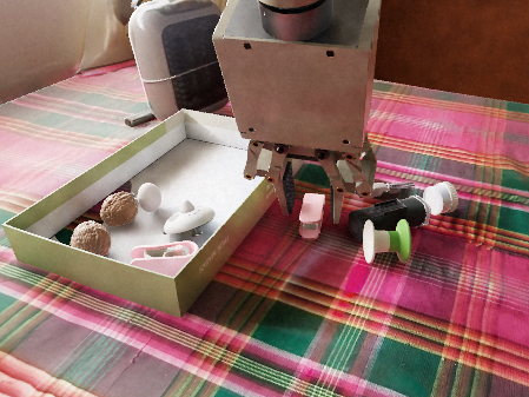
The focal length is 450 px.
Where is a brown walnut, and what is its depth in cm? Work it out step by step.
Location: (118, 205)
Edges: (101, 209), (137, 209)
Size in pixels = 137 - 101 = 36 px
Actual size ≈ 2.9 cm
Distance from the camera = focal length · actual size / size in pixels = 450 · 2.9 / 36 = 36.2 cm
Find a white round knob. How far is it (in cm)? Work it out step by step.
Location: (150, 202)
Edges: (141, 187), (157, 208)
Size in pixels = √((157 - 141)² + (208 - 187)²) = 26 px
Actual size ≈ 2.3 cm
Distance from the camera = focal length · actual size / size in pixels = 450 · 2.3 / 26 = 39.8 cm
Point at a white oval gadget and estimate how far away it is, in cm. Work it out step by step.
Location: (177, 226)
Edges: (176, 213), (202, 232)
Size in pixels = √((202 - 176)² + (232 - 213)²) = 32 px
Actual size ≈ 2.8 cm
Distance from the camera = focal length · actual size / size in pixels = 450 · 2.8 / 32 = 39.4 cm
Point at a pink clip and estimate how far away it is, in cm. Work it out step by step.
Location: (308, 223)
Edges: (300, 214), (322, 218)
Size in pixels = √((322 - 300)² + (218 - 214)²) = 22 px
Actual size ≈ 1.9 cm
Distance from the camera = focal length · actual size / size in pixels = 450 · 1.9 / 22 = 38.9 cm
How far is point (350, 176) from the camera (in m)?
0.336
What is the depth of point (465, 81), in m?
1.368
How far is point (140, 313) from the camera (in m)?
0.318
